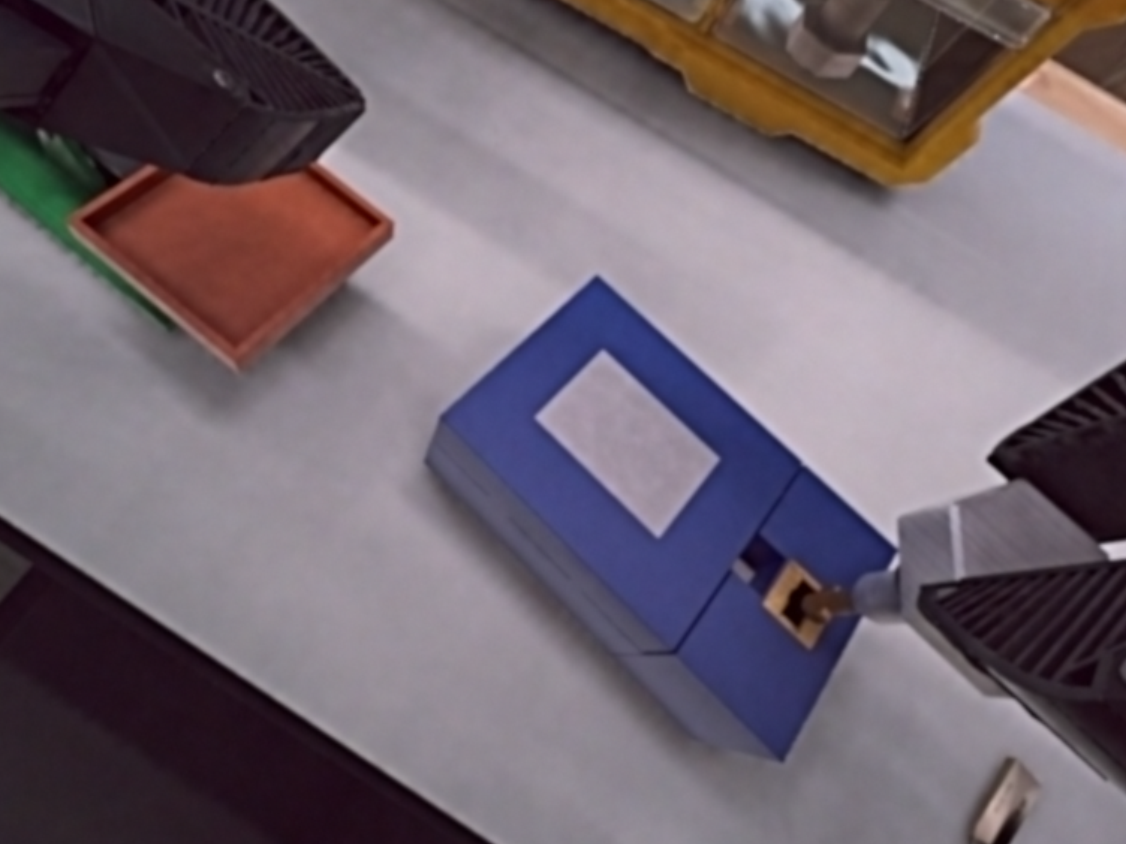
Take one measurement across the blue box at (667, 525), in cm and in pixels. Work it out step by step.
True span: about 13.0 cm
Opposite edges: (494, 366), (830, 676)
Span in the image = sqrt((830 - 494)^2 + (676 - 366)^2) = 457 px
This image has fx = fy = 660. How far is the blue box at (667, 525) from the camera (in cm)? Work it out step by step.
Depth = focal length * true span / span in the image = 660 * 13.0 / 457 = 18.8 cm
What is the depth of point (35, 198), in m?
0.242
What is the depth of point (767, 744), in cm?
17.4
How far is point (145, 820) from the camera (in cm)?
46.2
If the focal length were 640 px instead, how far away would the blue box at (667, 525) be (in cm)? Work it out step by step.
Depth = focal length * true span / span in the image = 640 * 13.0 / 457 = 18.2 cm
